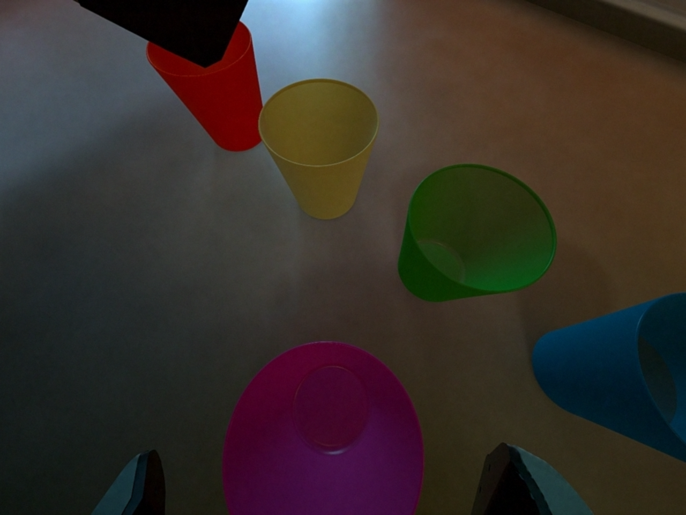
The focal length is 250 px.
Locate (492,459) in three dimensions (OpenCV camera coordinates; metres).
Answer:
(0.047, 0.063, 0.077)

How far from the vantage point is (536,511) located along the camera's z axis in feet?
0.170

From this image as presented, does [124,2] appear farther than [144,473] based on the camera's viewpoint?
No

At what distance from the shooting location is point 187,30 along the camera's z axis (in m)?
0.058

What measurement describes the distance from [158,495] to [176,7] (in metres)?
0.134

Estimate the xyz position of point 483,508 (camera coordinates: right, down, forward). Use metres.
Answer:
(0.042, 0.075, 0.073)

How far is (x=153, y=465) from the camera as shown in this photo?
7.9 centimetres

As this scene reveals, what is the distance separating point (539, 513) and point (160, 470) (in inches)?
4.34

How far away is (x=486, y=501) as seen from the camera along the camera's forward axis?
0.072m

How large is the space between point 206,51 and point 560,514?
0.133m

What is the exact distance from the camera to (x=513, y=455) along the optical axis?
2.43 inches

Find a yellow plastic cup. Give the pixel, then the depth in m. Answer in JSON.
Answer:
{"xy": [311, 119], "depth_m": 0.200}

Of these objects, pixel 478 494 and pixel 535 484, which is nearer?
pixel 535 484

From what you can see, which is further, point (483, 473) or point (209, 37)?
point (483, 473)

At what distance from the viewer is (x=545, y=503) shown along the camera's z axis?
0.053 meters

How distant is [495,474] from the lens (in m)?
0.070

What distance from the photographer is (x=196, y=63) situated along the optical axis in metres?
0.065

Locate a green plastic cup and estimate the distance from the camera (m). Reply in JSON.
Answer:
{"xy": [444, 235], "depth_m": 0.210}
